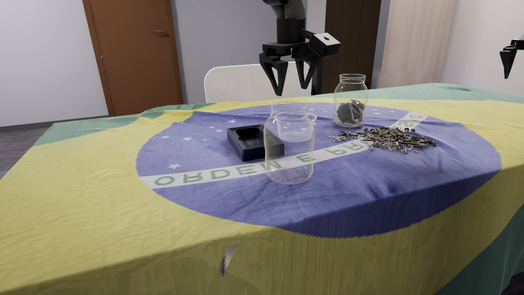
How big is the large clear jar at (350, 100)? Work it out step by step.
Real size ≈ 17.6 cm
Edges: (350, 126), (351, 73)
Apparent size = √((351 - 350)² + (126 - 73)²) = 53 px
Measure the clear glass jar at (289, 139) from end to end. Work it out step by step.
Real size ≈ 17.5 cm
Edges: (289, 101), (289, 184)
Apparent size = 184 - 101 = 83 px
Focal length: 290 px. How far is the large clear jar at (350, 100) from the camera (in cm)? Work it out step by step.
Distance = focal length × real size / apparent size = 290 × 17.6 / 53 = 96.3 cm
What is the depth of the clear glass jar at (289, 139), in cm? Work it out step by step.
Distance = focal length × real size / apparent size = 290 × 17.5 / 83 = 61.1 cm
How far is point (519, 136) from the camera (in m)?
0.83
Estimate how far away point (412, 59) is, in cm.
213.1
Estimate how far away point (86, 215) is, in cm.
52.5
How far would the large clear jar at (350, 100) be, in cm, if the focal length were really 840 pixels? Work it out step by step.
Distance = focal length × real size / apparent size = 840 × 17.6 / 53 = 278.9 cm
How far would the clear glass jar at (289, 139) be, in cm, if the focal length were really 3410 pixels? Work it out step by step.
Distance = focal length × real size / apparent size = 3410 × 17.5 / 83 = 719.0 cm
